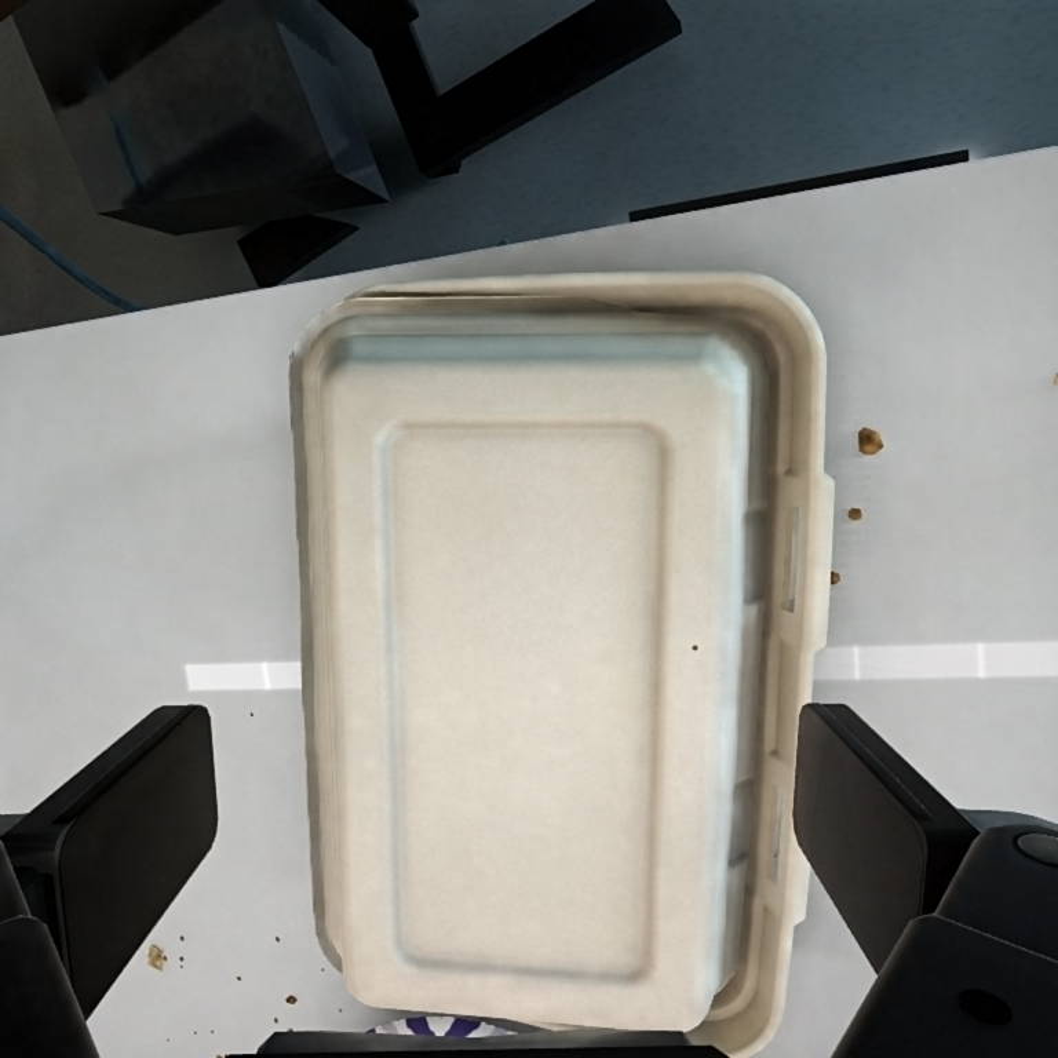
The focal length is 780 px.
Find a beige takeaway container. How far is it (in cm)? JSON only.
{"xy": [616, 489], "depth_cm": 20.4}
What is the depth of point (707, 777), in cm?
21.2
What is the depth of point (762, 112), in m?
1.010
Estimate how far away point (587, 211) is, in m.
1.087
